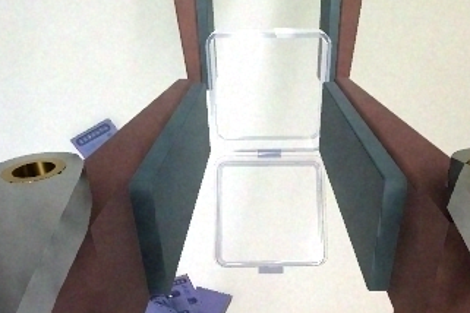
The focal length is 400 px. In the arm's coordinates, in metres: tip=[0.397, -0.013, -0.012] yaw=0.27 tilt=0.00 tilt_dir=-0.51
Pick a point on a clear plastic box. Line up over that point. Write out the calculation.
Clear plastic box: pixel (245, 95)
Going straight down, the gripper lands at: (263, 91)
Offset right in the picture: about -0.007 m
Offset up in the picture: about -0.001 m
Picture right, in the arm's axes = (cos(yaw), sin(yaw)) = (cos(0.27), sin(0.27)) = (0.964, 0.267)
Picture up, in the arm's axes = (-sin(yaw), cos(yaw)) = (-0.267, 0.964)
Move = offset right * picture right + offset up * picture up = -0.007 * (0.964, 0.267) + (-0.001) * (-0.267, 0.964) = (-0.006, -0.003) m
New position = tip + move = (0.397, -0.013) + (-0.006, -0.003) = (0.391, -0.016) m
Distance to move = sqrt((-0.006)^2 + (-0.003)^2) = 0.007 m
Lined up before the move (within 0.02 m)? 0.007 < 0.02, so yes
